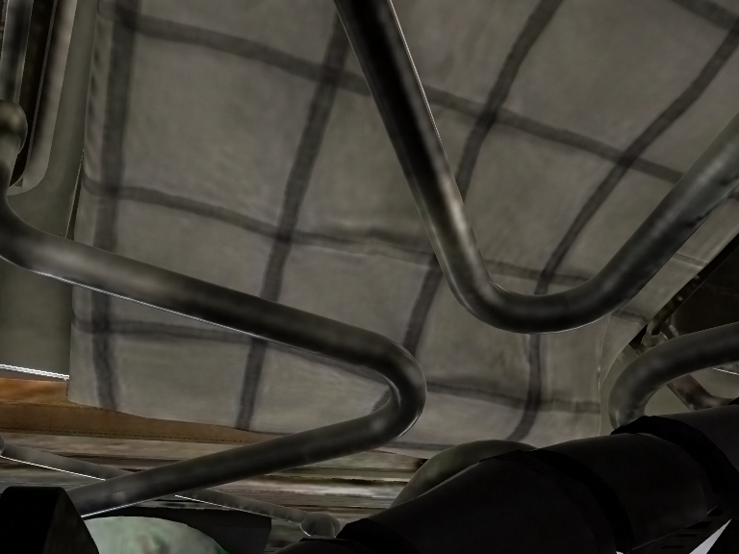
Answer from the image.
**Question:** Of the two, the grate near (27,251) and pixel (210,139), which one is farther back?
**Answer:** pixel (210,139)

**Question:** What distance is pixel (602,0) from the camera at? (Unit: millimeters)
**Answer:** 151

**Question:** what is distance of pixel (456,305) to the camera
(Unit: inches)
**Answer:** 7.5

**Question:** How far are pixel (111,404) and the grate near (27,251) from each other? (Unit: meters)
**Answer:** 0.091

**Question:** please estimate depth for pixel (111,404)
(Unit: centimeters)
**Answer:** 20.5

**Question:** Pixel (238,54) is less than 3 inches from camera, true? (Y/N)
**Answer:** N

